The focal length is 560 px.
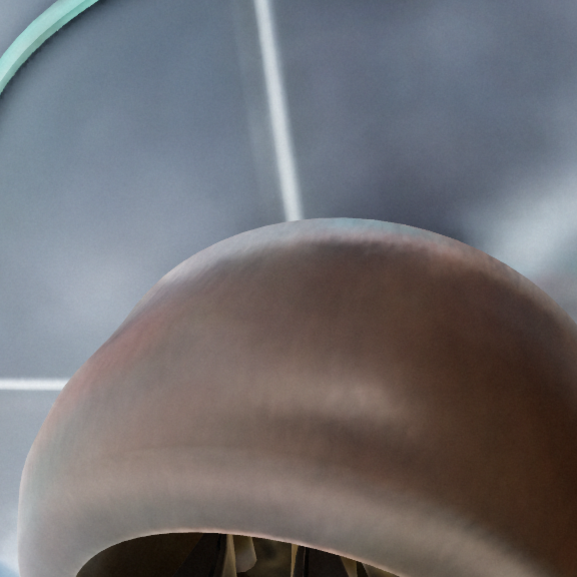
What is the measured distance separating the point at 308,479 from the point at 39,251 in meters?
0.17

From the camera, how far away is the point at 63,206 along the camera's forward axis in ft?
0.58

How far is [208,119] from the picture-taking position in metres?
0.15

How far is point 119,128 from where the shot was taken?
0.16 metres

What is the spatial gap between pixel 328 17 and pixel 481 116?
48 mm

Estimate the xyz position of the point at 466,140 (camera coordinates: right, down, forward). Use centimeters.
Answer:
(4.7, -4.0, 13.9)

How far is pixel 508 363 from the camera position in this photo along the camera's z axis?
0.198 feet

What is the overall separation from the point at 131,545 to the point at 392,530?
0.188 feet

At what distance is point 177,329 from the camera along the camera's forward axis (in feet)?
0.22

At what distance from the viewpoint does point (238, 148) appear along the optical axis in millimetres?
156

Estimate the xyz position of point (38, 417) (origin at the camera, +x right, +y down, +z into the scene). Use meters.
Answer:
(-0.105, 0.052, 0.211)

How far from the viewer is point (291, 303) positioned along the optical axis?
0.07 metres

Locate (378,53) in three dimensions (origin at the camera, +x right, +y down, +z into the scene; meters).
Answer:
(0.023, -0.063, 0.138)

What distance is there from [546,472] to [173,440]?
0.04 m

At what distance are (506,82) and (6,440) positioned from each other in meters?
0.24

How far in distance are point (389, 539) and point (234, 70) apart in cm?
13.4

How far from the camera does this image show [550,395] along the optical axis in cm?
5.9

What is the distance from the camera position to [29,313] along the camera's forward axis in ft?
0.64
